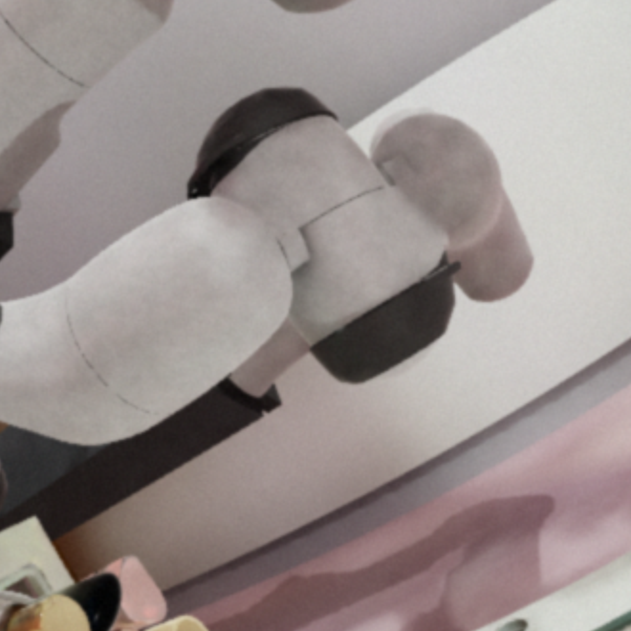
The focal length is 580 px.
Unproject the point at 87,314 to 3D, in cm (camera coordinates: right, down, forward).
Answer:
(-12.5, -0.2, 30.1)

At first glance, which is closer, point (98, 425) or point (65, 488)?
point (98, 425)

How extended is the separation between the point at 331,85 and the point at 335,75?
26 millimetres

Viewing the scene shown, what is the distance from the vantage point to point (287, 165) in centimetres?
34.7

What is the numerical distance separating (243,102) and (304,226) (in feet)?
0.32

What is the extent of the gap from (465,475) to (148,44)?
1317mm

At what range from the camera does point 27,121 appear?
1.170 ft

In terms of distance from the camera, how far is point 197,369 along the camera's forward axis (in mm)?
312

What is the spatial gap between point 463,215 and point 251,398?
41.9cm

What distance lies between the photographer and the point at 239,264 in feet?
0.96

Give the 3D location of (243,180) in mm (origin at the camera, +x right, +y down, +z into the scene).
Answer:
(-42, -83, 346)

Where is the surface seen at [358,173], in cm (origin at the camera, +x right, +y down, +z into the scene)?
(2.8, -9.0, 35.9)

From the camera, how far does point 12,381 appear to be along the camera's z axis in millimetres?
308

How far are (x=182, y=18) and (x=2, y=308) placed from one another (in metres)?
1.29

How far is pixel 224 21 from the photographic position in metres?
1.33

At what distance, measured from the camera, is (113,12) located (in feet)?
1.06

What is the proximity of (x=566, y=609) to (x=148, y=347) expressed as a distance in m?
0.37

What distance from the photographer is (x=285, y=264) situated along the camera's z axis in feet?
1.08

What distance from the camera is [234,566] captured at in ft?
4.36
